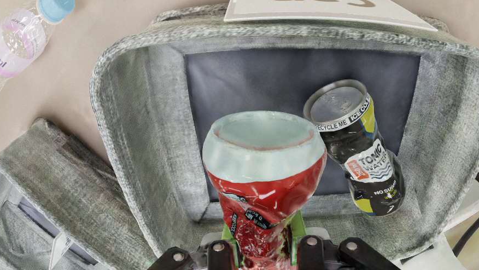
Aligning the claw with the can sign at (x=288, y=7) in the gripper's frame takes 1 cm to the right and 12 cm up.
The left-right offset of the black crumpled can at (x=335, y=117) with respect to the end effector is 5 cm to the right.
The clear plastic bottle at (x=18, y=36) lies to the gripper's left.
Centering the tool tip on the plastic sign at (x=60, y=245) calls for a sideways translation of 26 cm to the left.
